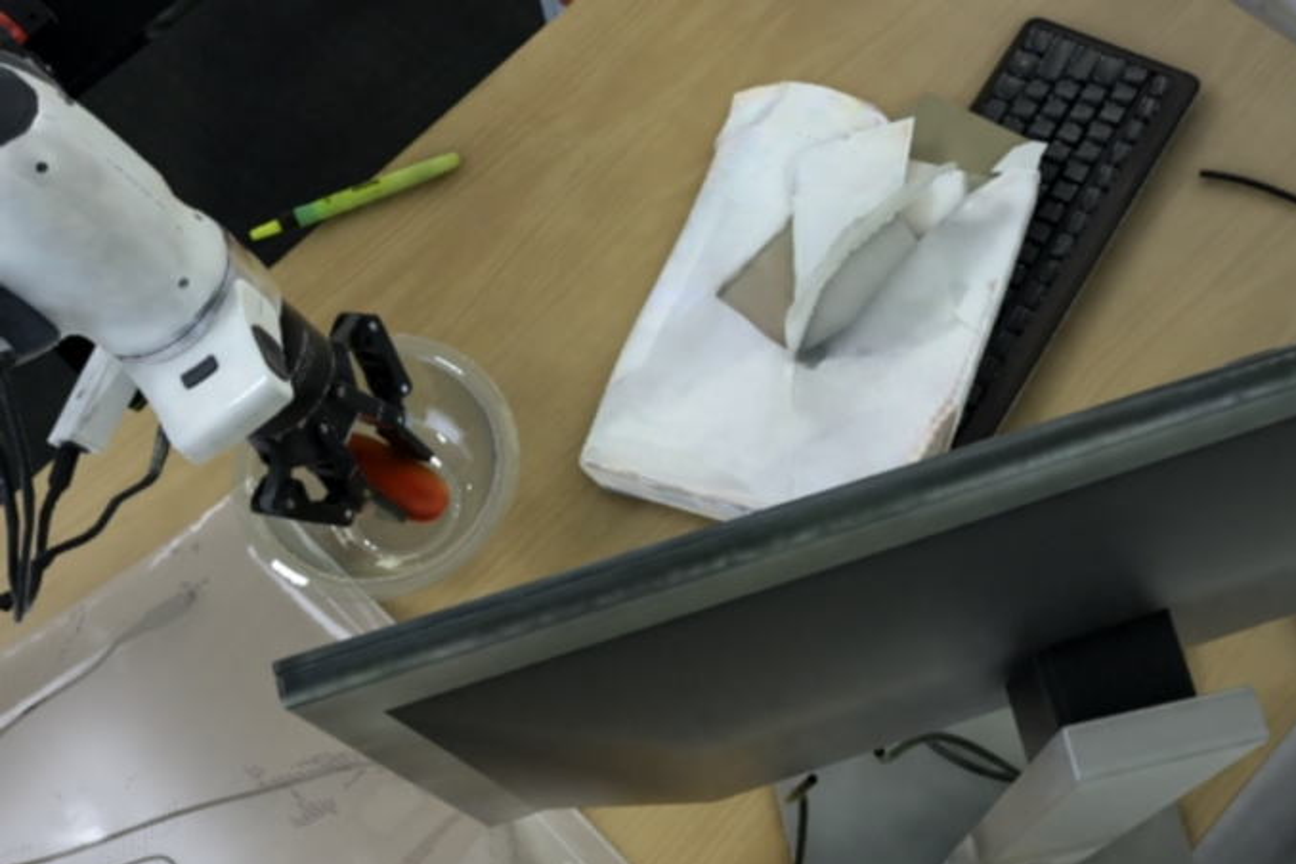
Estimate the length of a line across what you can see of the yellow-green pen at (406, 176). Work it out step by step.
True size ~ 8.3 cm
Opposite edges: (349, 198), (458, 157)
Size in the image = sqrt((458 - 349)**2 + (198 - 157)**2) = 116 px
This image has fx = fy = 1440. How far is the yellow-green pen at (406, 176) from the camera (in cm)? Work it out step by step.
Distance = focal length * true size / size in the image = 1440 * 8.3 / 116 = 103.0 cm
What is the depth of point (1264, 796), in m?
1.33
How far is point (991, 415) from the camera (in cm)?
95.2
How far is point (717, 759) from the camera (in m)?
0.55
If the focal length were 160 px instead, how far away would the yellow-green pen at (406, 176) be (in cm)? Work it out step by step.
Distance = focal length * true size / size in the image = 160 * 8.3 / 116 = 11.4 cm
